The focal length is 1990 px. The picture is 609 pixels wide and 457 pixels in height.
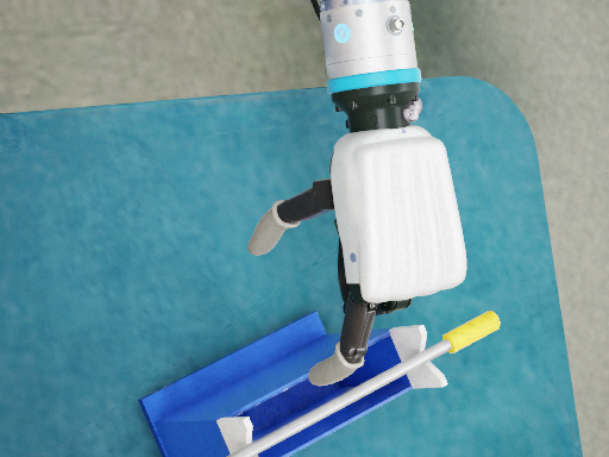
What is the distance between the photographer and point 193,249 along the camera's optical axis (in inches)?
58.30

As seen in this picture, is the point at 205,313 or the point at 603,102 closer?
the point at 205,313

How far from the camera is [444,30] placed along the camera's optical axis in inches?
98.29

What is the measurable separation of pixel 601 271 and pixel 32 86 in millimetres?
800

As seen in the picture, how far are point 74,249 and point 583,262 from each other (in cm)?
124.4

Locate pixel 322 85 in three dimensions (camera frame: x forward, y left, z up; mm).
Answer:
(2406, -22, 173)

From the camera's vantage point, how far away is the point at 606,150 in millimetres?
2598

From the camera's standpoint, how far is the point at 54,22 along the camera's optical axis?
2248mm

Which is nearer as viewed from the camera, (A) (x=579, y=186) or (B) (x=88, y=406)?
(B) (x=88, y=406)

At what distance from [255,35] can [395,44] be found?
1.165 metres

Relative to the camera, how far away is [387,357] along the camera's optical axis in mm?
1441

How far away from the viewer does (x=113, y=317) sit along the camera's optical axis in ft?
4.741

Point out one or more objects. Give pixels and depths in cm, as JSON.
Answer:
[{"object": "rod", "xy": [464, 337], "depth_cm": 140.9}]

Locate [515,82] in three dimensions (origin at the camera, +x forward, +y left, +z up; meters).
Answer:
(2.541, -0.269, 0.186)

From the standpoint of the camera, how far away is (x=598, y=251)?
257.7 cm

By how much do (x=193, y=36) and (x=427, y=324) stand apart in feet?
2.776

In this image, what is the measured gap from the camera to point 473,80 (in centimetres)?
161.8

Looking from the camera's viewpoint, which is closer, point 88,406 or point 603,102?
point 88,406
